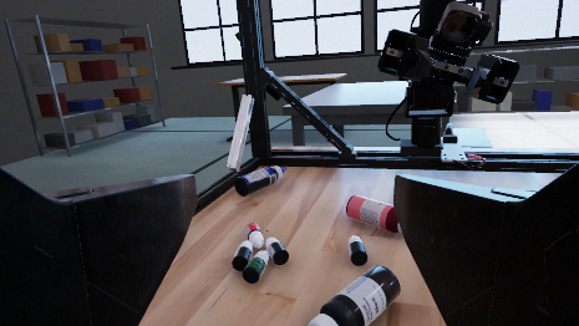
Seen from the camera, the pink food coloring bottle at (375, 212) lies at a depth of 48 centimetres.
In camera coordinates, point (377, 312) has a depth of 31 centimetres.
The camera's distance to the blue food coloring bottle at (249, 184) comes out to 64 centimetres.
